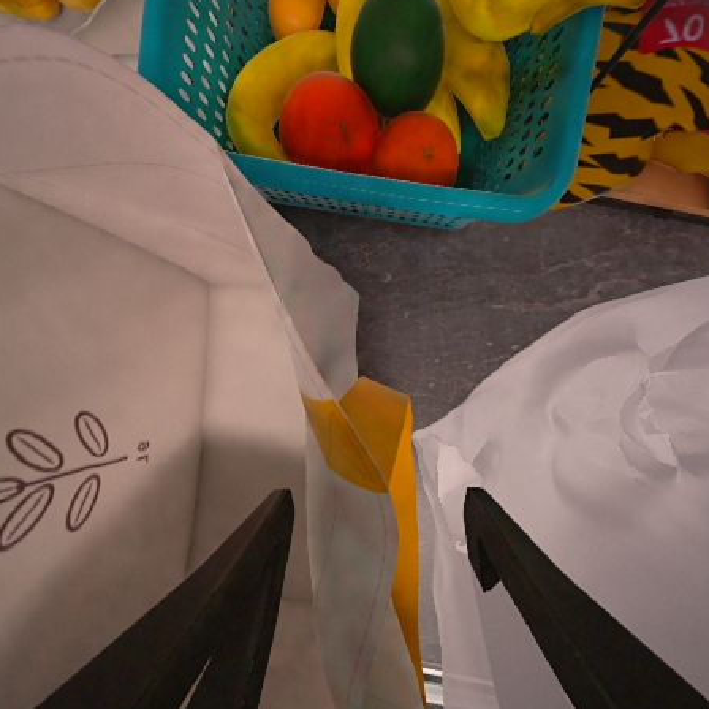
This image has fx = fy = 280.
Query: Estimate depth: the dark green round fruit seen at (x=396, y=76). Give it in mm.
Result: About 194 mm
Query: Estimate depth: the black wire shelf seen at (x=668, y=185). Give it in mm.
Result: About 240 mm
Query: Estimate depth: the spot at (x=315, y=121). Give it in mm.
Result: About 200 mm
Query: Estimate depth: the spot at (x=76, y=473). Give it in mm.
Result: About 180 mm
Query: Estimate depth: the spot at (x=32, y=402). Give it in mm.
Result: About 164 mm
